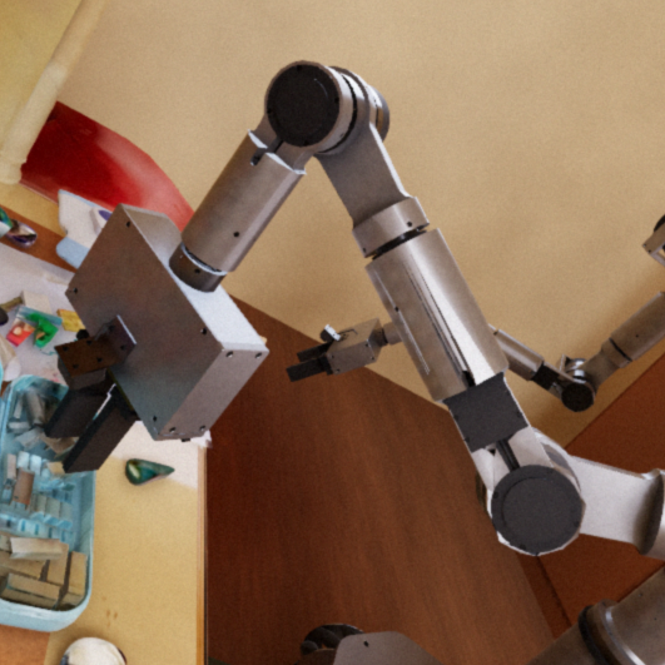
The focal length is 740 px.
* **the spot at (154, 282)-to-spot at (237, 653) depth gap (cm):** 105.9
* **farther item, the spot at (467, 597) vs the spot at (172, 566):** spot at (467, 597)
* **camera-to-spot at (110, 287) distance (cm):** 49.9
